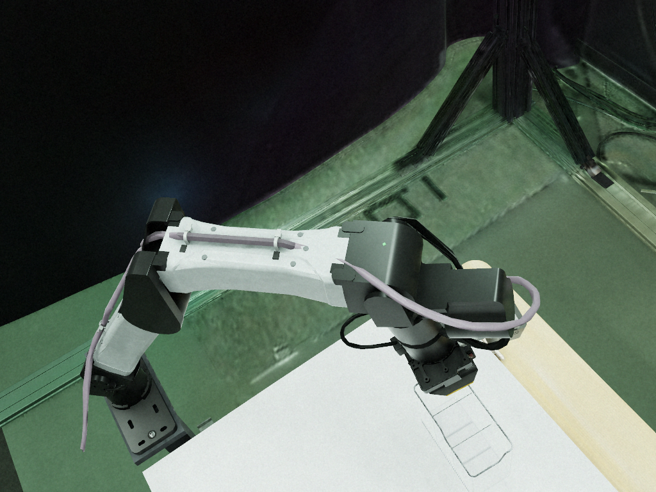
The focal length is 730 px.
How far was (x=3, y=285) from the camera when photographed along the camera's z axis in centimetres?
191.4

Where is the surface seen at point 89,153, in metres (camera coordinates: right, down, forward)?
(-0.572, -0.222, 1.742)

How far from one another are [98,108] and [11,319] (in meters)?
0.732

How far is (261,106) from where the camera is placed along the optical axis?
1.892 m

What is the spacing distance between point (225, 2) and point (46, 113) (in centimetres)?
46.9

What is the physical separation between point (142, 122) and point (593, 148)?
122.0 centimetres

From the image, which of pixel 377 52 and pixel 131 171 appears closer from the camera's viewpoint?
pixel 131 171

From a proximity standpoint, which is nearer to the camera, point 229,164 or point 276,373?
point 276,373

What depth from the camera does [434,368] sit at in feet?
2.538

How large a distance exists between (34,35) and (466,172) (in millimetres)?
1168

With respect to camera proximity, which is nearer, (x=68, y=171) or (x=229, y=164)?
(x=68, y=171)

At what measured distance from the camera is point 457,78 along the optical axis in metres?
2.288

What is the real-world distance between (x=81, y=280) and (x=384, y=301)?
1.560 m

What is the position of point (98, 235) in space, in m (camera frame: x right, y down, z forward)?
(-0.607, -0.028, 1.921)

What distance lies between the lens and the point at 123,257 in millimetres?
2016

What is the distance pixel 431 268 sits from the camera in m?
0.689

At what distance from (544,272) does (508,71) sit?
0.558 m

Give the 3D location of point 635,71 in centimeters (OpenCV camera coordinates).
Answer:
(84.7, -48.1, 200.4)

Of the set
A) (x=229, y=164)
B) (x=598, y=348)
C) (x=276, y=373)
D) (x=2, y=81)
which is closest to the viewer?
(x=2, y=81)

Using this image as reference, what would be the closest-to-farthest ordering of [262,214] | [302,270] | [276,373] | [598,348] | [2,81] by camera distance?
[302,270], [2,81], [598,348], [276,373], [262,214]

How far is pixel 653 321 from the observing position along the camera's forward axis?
170.0 cm

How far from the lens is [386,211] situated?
2031 millimetres

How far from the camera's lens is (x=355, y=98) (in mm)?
2058
